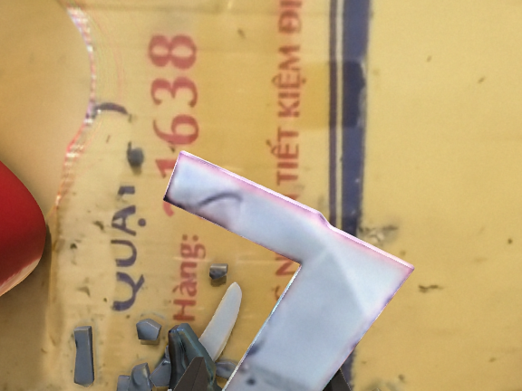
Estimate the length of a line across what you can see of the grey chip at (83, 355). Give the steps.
Physical span ~ 4.8 cm
Endpoints: (83, 325), (83, 386)
Apparent span = 386 - 325 = 61 px
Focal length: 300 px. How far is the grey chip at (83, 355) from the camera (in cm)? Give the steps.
Depth = focal length * physical span / apparent span = 300 * 4.8 / 61 = 23.6 cm
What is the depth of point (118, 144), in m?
0.221
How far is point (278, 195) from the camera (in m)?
0.088
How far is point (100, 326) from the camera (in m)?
0.233
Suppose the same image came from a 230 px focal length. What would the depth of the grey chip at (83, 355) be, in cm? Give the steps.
Depth = focal length * physical span / apparent span = 230 * 4.8 / 61 = 18.1 cm
